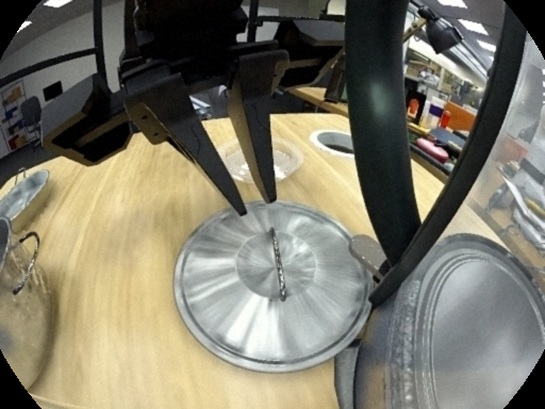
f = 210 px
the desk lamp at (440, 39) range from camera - 39.4 cm
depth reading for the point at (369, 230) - 15.3 cm
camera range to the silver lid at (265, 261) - 12.3 cm
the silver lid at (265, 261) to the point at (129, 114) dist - 10.7 cm
